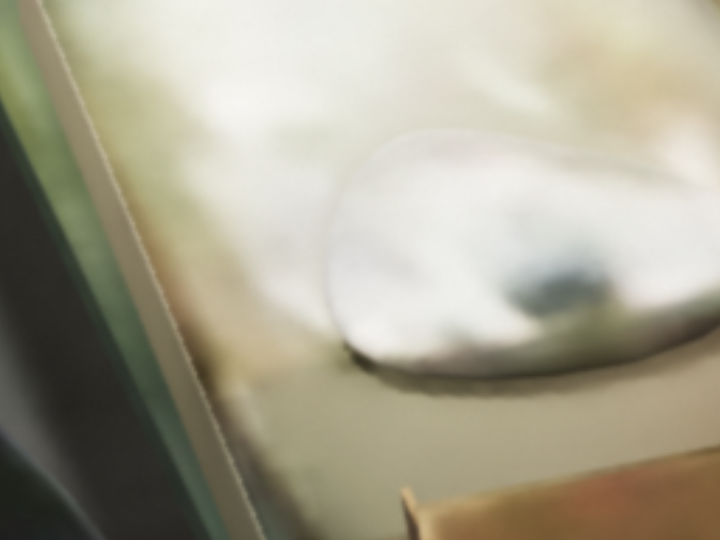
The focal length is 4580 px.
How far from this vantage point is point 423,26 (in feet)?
7.95

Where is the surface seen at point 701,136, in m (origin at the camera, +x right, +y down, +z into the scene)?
(0.174, -0.068, 2.328)

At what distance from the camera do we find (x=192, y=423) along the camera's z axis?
220.6 cm

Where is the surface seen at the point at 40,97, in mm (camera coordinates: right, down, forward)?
(-174, -94, 2492)

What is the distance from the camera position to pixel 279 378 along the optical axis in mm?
2168

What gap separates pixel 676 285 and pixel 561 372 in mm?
73

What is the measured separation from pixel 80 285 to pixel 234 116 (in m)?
0.12

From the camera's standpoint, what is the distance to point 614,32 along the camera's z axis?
241.3 cm

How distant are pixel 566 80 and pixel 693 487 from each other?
0.48m

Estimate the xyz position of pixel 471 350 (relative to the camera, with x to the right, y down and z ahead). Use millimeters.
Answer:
(52, 38, 2150)

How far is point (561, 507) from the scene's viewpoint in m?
1.92

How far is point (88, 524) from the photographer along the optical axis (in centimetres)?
234.8

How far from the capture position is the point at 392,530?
2.07m

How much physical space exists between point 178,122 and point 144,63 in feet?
0.20

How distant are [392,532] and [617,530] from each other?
159 millimetres

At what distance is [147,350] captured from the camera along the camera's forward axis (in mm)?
2294

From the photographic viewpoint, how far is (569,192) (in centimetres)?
223.0
